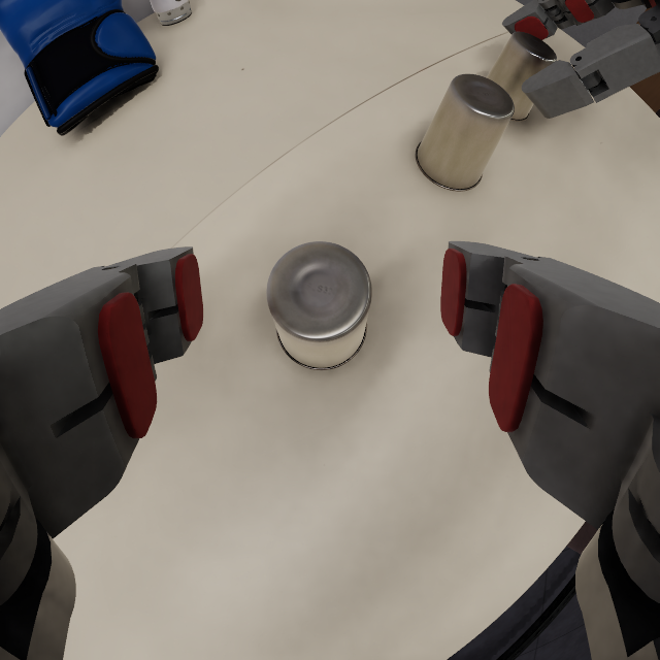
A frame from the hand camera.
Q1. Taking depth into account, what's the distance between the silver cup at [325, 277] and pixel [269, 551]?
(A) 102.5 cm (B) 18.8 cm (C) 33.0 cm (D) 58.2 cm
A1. B

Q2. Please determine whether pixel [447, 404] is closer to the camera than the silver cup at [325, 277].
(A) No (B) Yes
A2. A

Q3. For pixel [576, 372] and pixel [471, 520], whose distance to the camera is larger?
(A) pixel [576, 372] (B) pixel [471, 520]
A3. B

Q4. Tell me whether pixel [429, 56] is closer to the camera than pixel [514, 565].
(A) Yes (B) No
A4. B

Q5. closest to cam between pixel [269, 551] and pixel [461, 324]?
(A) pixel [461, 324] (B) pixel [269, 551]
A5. A

